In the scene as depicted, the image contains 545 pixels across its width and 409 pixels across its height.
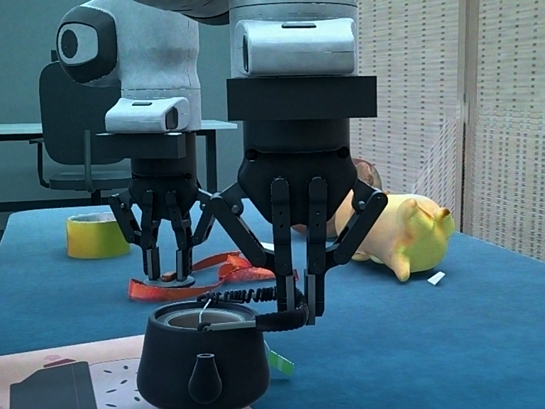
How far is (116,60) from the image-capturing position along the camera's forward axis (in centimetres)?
86.9

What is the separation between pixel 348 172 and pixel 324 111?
0.271ft

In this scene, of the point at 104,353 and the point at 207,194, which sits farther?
the point at 207,194

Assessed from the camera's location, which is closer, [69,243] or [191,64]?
[191,64]

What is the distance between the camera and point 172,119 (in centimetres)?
83.9

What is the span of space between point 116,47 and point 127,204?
0.180 metres

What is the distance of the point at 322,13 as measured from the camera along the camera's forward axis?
0.496m

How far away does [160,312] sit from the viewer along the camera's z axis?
57.7cm

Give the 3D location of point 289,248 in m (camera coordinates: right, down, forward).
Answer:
(0.012, 0.031, 0.547)

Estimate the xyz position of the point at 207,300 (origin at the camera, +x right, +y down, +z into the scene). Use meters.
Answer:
(-0.049, 0.073, 0.597)

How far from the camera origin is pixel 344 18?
0.503m

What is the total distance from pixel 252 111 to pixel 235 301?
0.599ft

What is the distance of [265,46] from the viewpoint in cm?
45.4

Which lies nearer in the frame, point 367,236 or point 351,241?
point 351,241

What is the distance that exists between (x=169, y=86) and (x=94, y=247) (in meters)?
0.363

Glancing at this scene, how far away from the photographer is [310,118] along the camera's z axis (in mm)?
469

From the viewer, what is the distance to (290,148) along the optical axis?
0.513 metres
